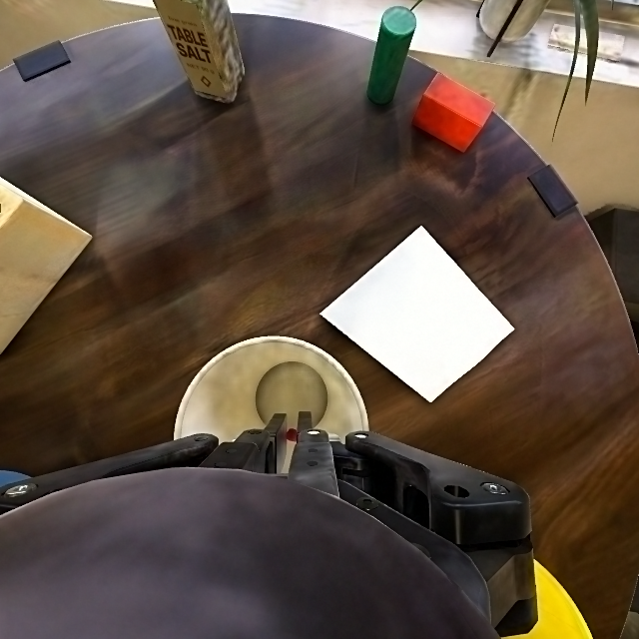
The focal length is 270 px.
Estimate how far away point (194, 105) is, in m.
0.274
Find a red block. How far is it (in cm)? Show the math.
Position in the image: (446, 119)
Opposite edges: (422, 96), (481, 129)
Size in the image = √((481 − 422)² + (129 − 96)²) = 68 px
Real size ≈ 6.0 cm
Distance = focal length × real size / size in the image = 270 × 6.0 / 68 = 23.8 cm
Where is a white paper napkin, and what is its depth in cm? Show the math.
Position in the image: (431, 348)
Opposite edges: (370, 269), (464, 373)
Size in the image = √((464 − 370)² + (373 − 269)²) = 140 px
Real size ≈ 12.2 cm
Distance = focal length × real size / size in the image = 270 × 12.2 / 140 = 23.5 cm
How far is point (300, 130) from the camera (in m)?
0.273
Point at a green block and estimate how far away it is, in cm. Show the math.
Position in the image: (395, 48)
Opposite edges: (374, 52), (405, 58)
Size in the image = √((405 − 374)² + (58 − 52)²) = 32 px
Real size ≈ 2.8 cm
Distance = focal length × real size / size in the image = 270 × 2.8 / 32 = 23.6 cm
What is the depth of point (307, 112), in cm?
27.5
